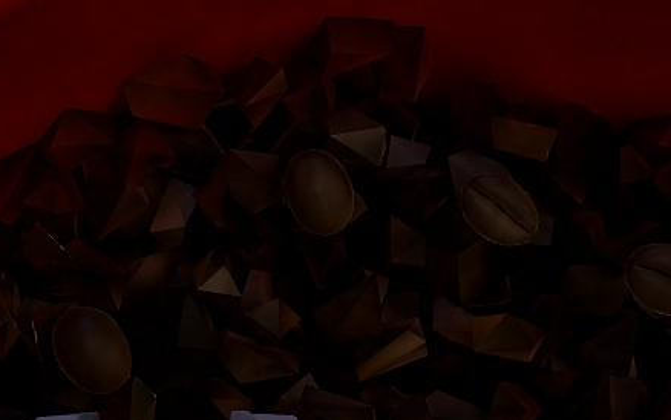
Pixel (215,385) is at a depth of 15.7 cm.
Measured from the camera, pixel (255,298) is 15.4 cm away.
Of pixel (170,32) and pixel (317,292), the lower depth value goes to pixel (170,32).
